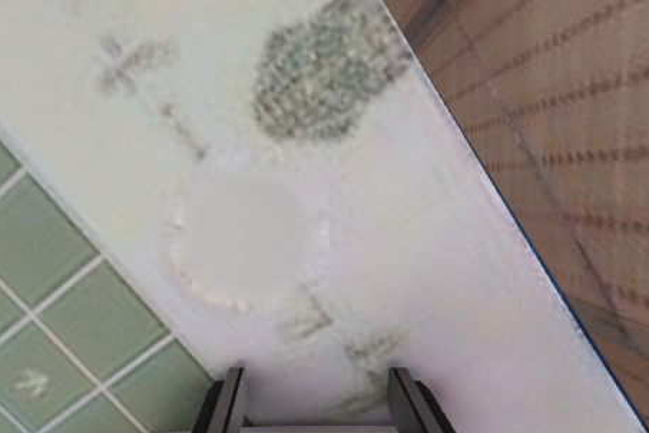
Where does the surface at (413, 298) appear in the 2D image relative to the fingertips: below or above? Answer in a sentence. In the 2D image, the surface at (413, 298) is above the fingertips.
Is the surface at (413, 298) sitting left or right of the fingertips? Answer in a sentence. I'm going with right.
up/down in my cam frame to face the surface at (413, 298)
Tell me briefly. Up, in its own frame.
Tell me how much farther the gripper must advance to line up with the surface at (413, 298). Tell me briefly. About 0.7 cm along the axis.
